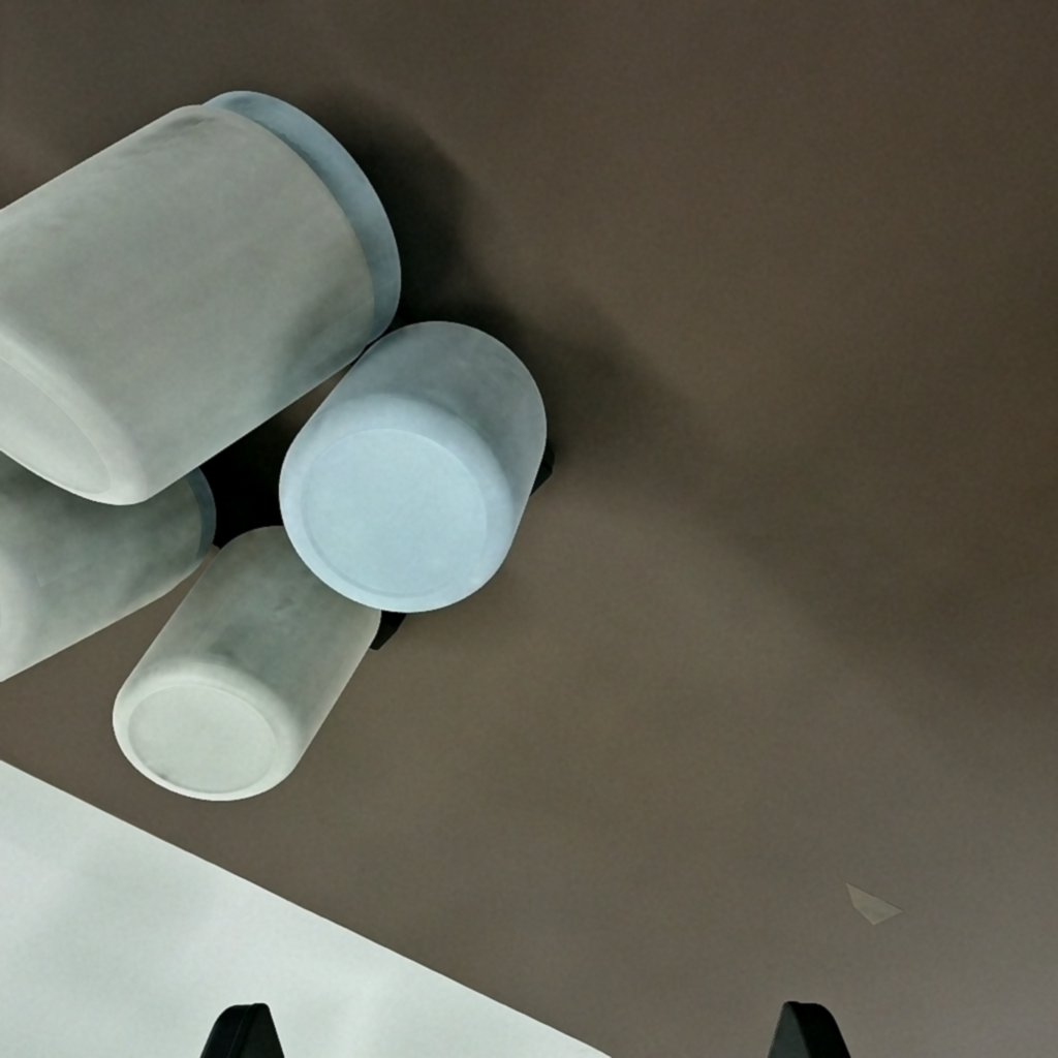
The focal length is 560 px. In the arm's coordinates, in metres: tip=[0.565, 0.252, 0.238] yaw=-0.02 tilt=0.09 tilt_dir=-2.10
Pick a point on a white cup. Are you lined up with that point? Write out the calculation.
White cup: pixel (253, 696)
Going straight down, the gripper lands at: (545, 514)
Offset right in the picture ≈ -0.085 m
Offset up in the picture ≈ -0.009 m
Picture right, in the arm's axes = (cos(yaw), sin(yaw)) = (cos(-0.02), sin(-0.02)) = (1.000, -0.020)
Picture up, in the arm's axes = (-sin(yaw), cos(yaw)) = (0.020, 1.000)
Move = offset right × picture right + offset up × picture up = -0.085 × (1.000, -0.020) + (-0.009) × (0.020, 1.000) = (-0.085, -0.007) m
New position = tip + move = (0.565, 0.252) + (-0.085, -0.007) = (0.480, 0.245) m
Length of the move = √((-0.085)² + (-0.007)²) = 0.085 m
Lined up (within 0.02 m)? 0.085 ≥ 0.02, so no
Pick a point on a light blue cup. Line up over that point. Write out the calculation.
Light blue cup: pixel (419, 446)
Going straight down, the gripper lands at: (545, 514)
Offset right in the picture ≈ -0.027 m
Offset up in the picture ≈ 0.071 m
Picture right, in the arm's axes = (cos(yaw), sin(yaw)) = (cos(-0.02), sin(-0.02)) = (1.000, -0.020)
Picture up, in the arm's axes = (-sin(yaw), cos(yaw)) = (0.020, 1.000)
Move = offset right × picture right + offset up × picture up = -0.027 × (1.000, -0.020) + 0.071 × (0.020, 1.000) = (-0.026, 0.072) m
New position = tip + move = (0.565, 0.252) + (-0.026, 0.072) = (0.539, 0.324) m
Length of the move = √((-0.026)² + 0.072²) = 0.077 m
Lined up before the move (within 0.02 m)? 0.077 ≥ 0.02, so no
